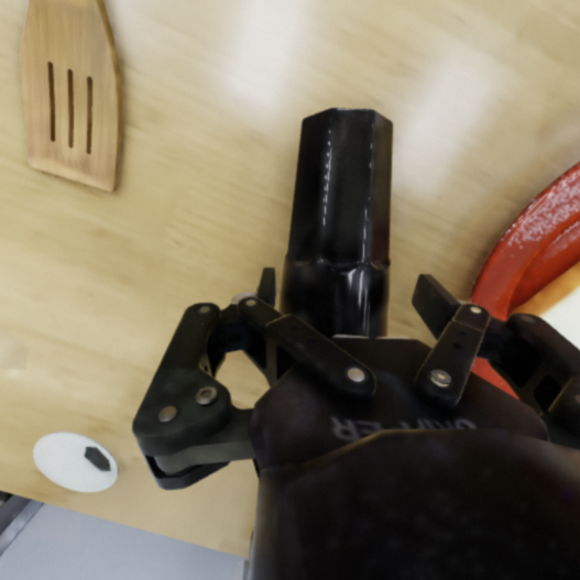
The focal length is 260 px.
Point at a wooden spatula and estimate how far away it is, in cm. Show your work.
Position in the image: (75, 109)
Opposite edges: (22, 83), (120, 83)
Size in the image = 120 - 22 = 98 px
True size ≈ 6.2 cm
Depth = focal length * true size / size in the image = 260 * 6.2 / 98 = 16.4 cm
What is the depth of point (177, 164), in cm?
18.5
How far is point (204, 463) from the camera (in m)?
0.07
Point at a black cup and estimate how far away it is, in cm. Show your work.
Position in the image: (354, 262)
Opposite edges: (290, 221), (390, 224)
Size in the image = sqrt((390 - 290)^2 + (224 - 221)^2) = 100 px
True size ≈ 5.8 cm
Depth = focal length * true size / size in the image = 260 * 5.8 / 100 = 15.1 cm
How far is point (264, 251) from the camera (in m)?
0.20
